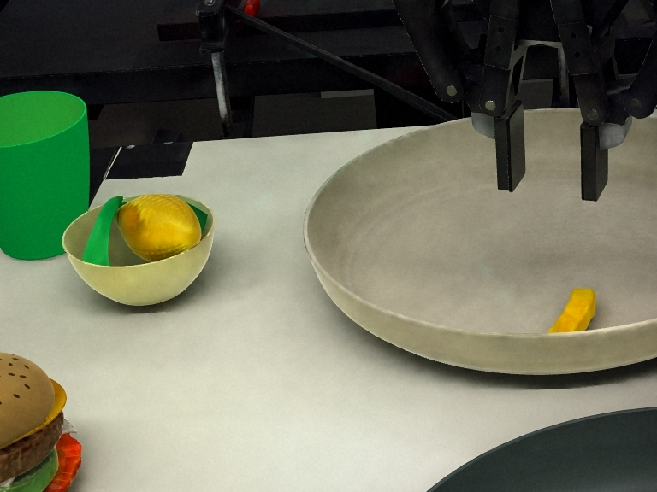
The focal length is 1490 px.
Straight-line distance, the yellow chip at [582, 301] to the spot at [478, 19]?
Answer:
34.8 centimeters
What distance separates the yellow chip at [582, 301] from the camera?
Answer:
72.2 centimeters
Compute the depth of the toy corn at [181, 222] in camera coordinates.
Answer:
76.3 centimeters
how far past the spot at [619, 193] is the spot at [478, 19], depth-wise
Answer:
17.3 centimeters
